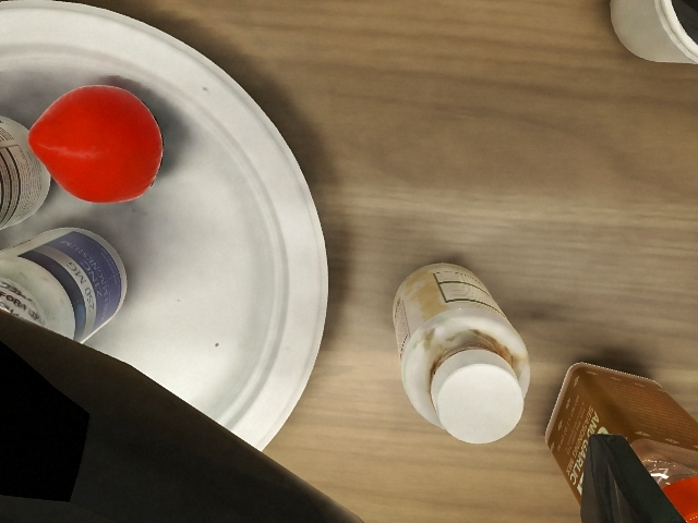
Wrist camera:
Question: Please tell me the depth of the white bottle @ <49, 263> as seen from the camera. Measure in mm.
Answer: 236

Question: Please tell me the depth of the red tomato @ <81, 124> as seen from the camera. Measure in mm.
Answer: 232

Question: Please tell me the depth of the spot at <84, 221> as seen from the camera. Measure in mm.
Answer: 283

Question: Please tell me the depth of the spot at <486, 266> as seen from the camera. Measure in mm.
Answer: 286

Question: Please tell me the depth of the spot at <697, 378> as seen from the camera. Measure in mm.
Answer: 296

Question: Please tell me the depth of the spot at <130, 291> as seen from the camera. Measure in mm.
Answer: 290

